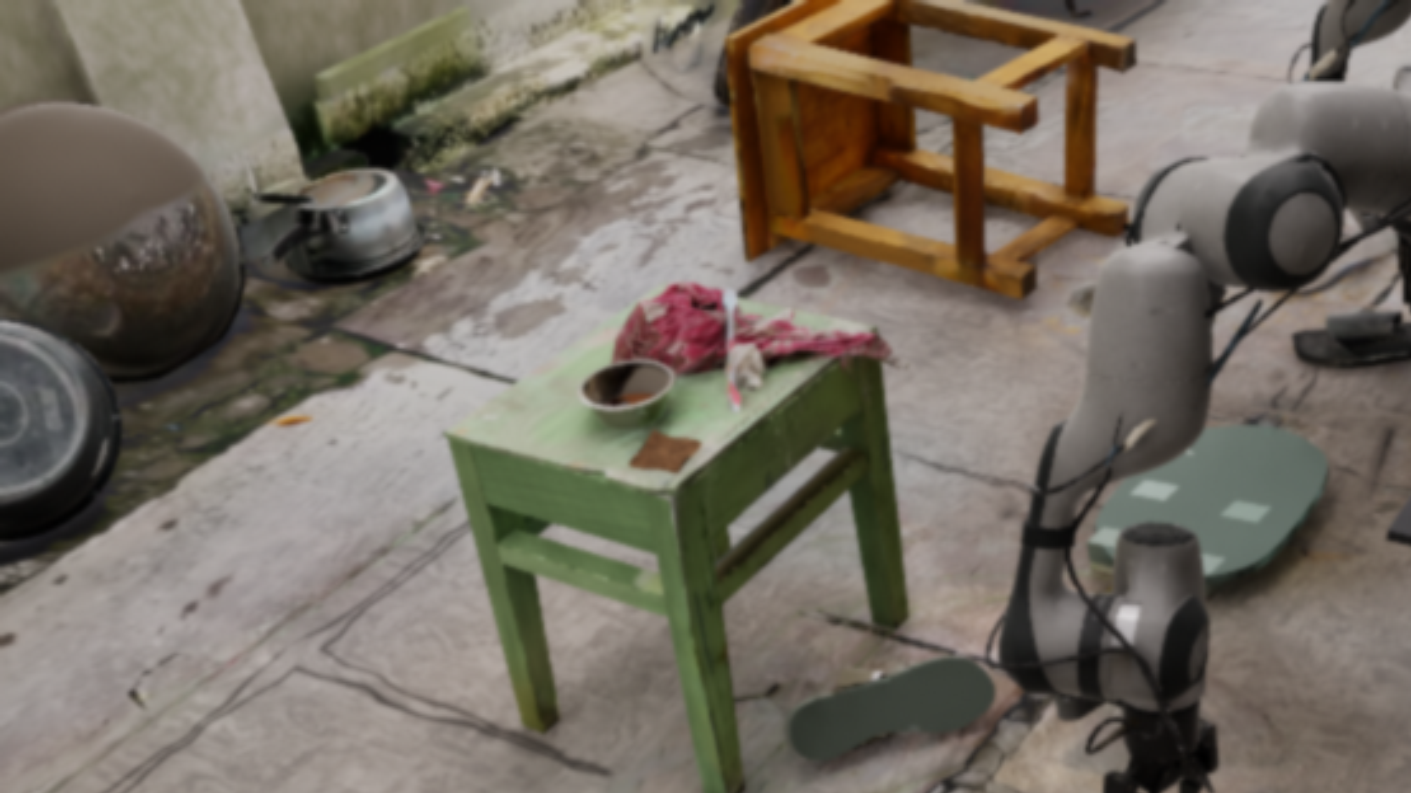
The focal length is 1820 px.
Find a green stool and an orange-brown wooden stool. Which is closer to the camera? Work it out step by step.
Green stool: pixel (517, 494), depth ~ 203.9 cm
Orange-brown wooden stool: pixel (842, 120), depth ~ 342.7 cm
Compare the depths: 203.9 < 342.7
Answer: green stool
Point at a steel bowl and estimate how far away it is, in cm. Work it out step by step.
Pixel: (629, 392)
Opposite edges: (577, 395), (668, 395)
Apparent size = 668 - 577 = 91 px
Physical size ~ 10.4 cm
Depth = focal length * physical size / apparent size = 1820 * 10.4 / 91 = 208.0 cm
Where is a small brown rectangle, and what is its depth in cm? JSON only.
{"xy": [674, 456], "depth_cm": 194.3}
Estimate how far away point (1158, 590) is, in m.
1.651
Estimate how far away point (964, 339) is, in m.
3.009
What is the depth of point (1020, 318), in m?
3.046
